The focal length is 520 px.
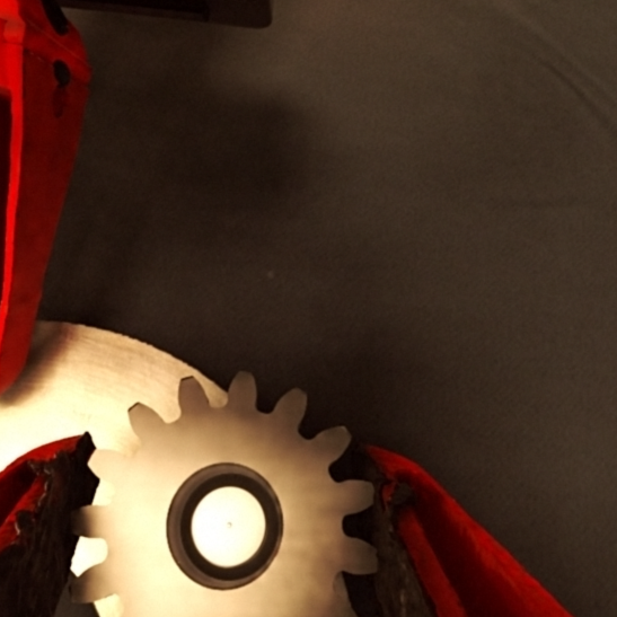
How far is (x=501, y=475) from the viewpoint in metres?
0.11

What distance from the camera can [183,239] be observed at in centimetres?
12.9

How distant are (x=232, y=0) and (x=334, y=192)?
56mm

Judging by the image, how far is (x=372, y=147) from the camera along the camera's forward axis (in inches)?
5.74

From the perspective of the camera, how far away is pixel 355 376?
0.12 m

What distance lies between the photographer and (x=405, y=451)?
114 millimetres

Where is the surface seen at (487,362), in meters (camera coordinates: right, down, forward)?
(0.041, 0.012, 0.124)

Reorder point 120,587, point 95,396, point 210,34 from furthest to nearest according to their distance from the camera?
point 210,34, point 95,396, point 120,587

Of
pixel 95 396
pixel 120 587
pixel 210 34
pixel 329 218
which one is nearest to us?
pixel 120 587

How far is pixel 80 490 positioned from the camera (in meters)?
0.07

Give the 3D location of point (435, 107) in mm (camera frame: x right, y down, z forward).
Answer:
(36, -58, 153)

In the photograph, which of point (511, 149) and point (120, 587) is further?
point (511, 149)

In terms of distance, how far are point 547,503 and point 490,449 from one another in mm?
15

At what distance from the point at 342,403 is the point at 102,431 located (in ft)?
0.17

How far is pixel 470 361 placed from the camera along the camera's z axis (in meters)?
0.12

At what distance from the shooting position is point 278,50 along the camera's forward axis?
0.16m

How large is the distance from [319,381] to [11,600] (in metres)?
0.08

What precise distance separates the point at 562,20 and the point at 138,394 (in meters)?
0.17

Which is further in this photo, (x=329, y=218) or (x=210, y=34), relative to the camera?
(x=210, y=34)

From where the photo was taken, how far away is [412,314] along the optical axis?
127mm

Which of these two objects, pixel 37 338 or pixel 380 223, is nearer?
pixel 37 338

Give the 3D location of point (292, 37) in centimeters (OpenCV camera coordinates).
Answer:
(-0.5, -8.3, 16.0)
